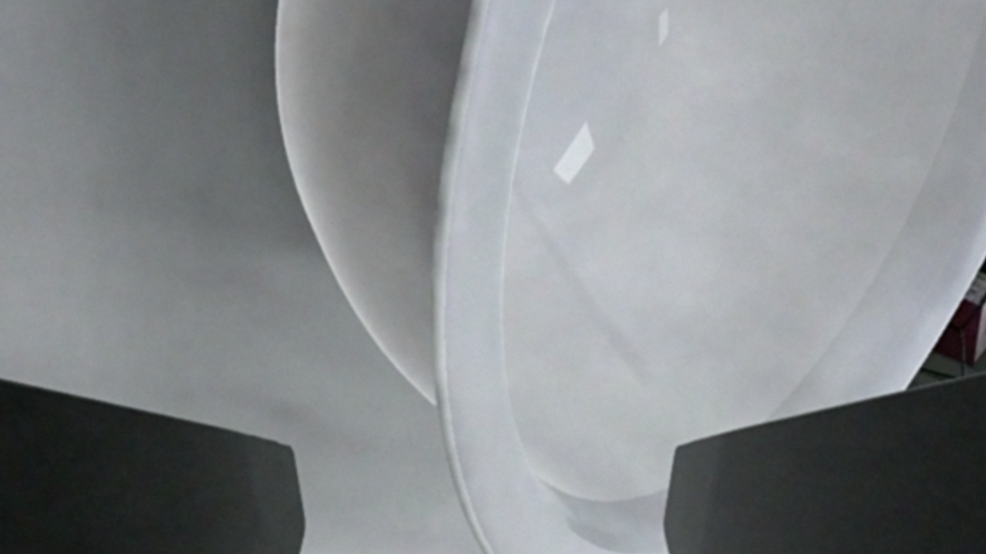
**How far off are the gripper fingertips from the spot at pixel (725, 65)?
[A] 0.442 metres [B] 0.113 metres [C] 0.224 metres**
[C] 0.224 metres

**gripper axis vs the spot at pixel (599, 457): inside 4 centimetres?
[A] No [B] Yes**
[A] No

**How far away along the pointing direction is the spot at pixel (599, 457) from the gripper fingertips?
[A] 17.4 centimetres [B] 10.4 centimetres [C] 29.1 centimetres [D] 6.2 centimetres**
[B] 10.4 centimetres

